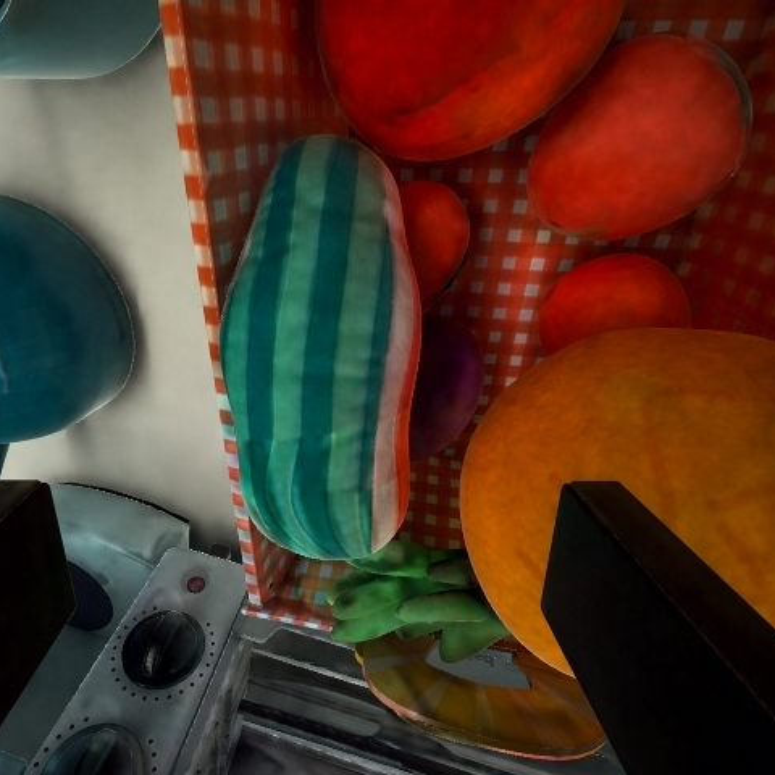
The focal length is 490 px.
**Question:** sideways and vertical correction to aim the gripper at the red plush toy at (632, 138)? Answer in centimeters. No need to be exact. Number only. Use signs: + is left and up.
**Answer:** (-8, 6)

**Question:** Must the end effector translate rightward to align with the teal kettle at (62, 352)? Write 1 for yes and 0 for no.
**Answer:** 0

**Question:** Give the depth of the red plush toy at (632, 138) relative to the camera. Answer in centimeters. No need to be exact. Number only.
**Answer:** 13

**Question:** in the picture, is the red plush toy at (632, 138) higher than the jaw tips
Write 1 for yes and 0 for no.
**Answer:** 1

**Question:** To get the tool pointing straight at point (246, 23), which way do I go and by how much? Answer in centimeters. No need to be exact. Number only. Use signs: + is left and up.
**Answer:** (2, 8)

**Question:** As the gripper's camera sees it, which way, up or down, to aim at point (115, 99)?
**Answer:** up

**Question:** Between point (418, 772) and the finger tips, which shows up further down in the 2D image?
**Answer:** point (418, 772)

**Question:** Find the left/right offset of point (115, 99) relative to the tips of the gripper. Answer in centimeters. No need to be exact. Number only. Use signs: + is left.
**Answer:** 9

